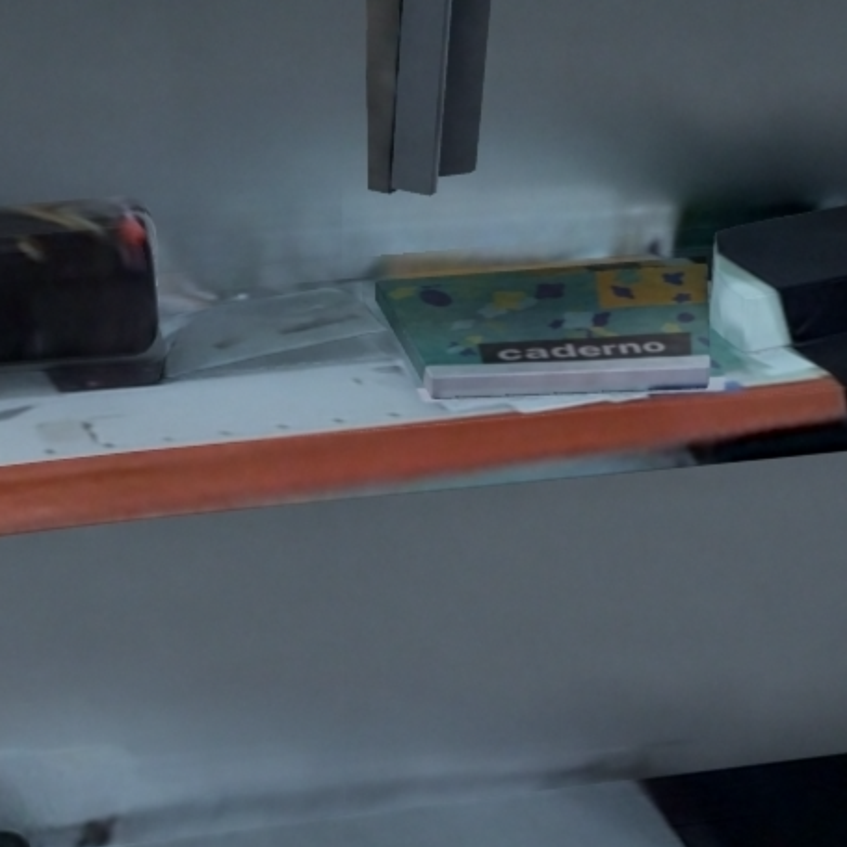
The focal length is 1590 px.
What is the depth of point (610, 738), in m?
1.498
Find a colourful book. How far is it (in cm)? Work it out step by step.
Position in the image: (593, 325)
Endpoints: (397, 338), (709, 322)
Size in pixels = sqrt((709 - 397)**2 + (338 - 322)**2) = 312 px
Real size ~ 20.9 cm
Distance from the camera = focal length * real size / size in pixels = 1590 * 20.9 / 312 = 106.5 cm
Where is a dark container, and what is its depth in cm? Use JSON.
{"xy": [30, 268], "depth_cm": 102.3}
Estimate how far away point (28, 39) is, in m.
1.109
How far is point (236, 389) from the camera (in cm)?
102.5
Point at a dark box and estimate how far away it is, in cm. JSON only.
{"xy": [834, 259], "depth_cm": 110.2}
